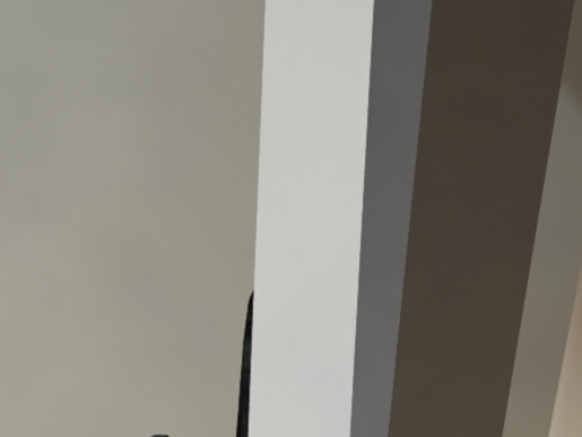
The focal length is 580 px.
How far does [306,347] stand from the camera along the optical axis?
92 millimetres

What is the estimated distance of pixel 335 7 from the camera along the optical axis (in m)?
0.094

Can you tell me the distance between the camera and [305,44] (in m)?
0.094

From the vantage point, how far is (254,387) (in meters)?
0.092

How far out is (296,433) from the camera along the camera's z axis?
9.1 cm

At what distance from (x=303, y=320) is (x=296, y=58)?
0.041m

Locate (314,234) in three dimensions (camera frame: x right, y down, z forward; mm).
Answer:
(4, 3, 93)

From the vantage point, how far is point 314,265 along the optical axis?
92mm

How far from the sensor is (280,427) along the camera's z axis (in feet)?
0.300

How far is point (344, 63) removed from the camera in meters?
0.094

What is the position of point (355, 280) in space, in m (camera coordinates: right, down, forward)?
(0.010, 0.010, 0.092)
